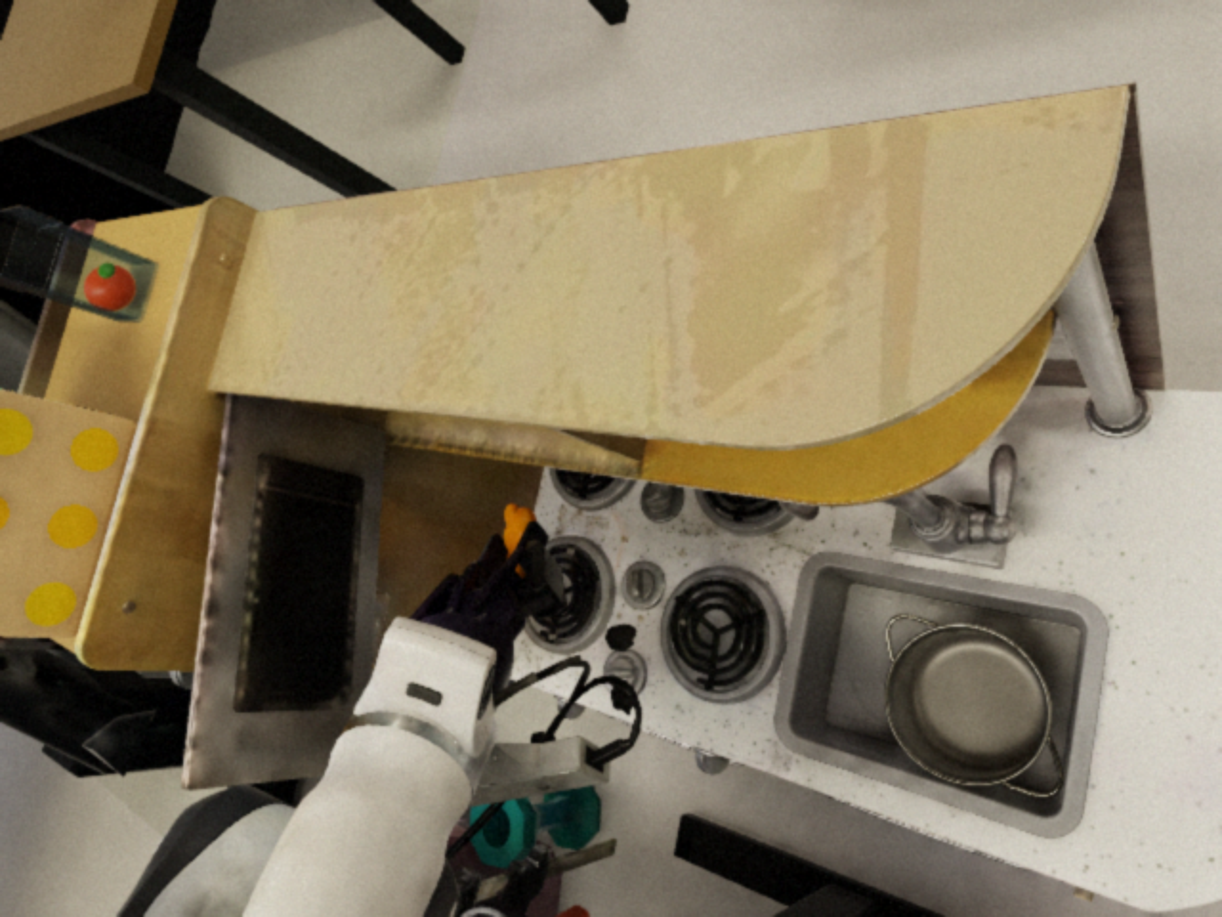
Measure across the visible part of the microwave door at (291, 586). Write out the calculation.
Physical size ≈ 30.8 cm
Edge pixels: (269, 781), (313, 409)
Size in pixels = √((313 - 269)² + (781 - 409)²) = 375 px
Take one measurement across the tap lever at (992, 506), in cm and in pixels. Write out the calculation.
Physical size ≈ 7.2 cm
Edge pixels: (992, 453), (992, 544)
Size in pixels = 544 - 453 = 91 px
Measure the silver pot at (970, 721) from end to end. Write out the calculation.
Physical size ≈ 13.0 cm
Edge pixels: (962, 784), (987, 626)
Size in pixels = √((987 - 962)² + (784 - 626)²) = 160 px
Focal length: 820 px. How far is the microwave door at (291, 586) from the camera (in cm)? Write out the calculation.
Distance = focal length · physical size / size in pixels = 820 · 30.8 / 375 = 67.3 cm
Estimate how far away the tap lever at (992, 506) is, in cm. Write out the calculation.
Distance = focal length · physical size / size in pixels = 820 · 7.2 / 91 = 64.9 cm
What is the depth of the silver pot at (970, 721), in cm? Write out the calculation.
Distance = focal length · physical size / size in pixels = 820 · 13.0 / 160 = 66.6 cm
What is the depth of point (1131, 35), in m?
1.26
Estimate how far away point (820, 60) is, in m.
1.58
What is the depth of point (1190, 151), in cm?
117.6
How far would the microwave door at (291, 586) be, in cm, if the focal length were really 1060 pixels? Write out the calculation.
Distance = focal length · physical size / size in pixels = 1060 · 30.8 / 375 = 87.1 cm
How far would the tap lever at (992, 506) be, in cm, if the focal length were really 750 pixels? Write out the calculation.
Distance = focal length · physical size / size in pixels = 750 · 7.2 / 91 = 59.3 cm
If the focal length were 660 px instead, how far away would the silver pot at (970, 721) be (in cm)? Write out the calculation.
Distance = focal length · physical size / size in pixels = 660 · 13.0 / 160 = 53.6 cm
